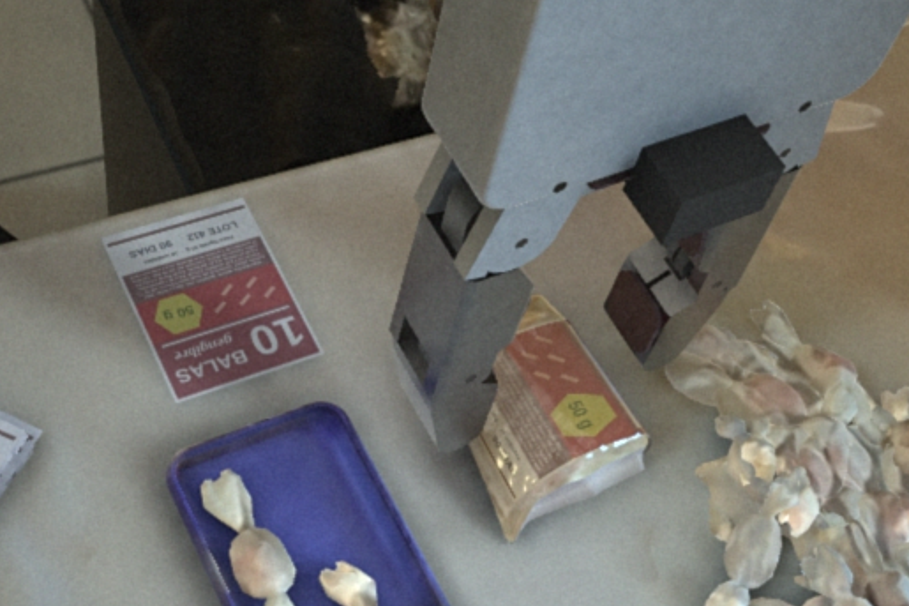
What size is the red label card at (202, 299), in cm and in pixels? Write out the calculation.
Physical size: about 6.7 cm
Opposite edges: (141, 328), (278, 265)
Apparent size = sqrt((278 - 141)^2 + (328 - 265)^2) = 151 px
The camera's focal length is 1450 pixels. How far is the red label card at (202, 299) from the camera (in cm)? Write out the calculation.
Distance = focal length * physical size / apparent size = 1450 * 6.7 / 151 = 64.3 cm
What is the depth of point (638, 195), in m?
0.455
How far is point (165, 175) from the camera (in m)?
1.253
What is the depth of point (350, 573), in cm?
56.0
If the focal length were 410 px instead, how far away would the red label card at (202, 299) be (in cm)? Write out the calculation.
Distance = focal length * physical size / apparent size = 410 * 6.7 / 151 = 18.2 cm
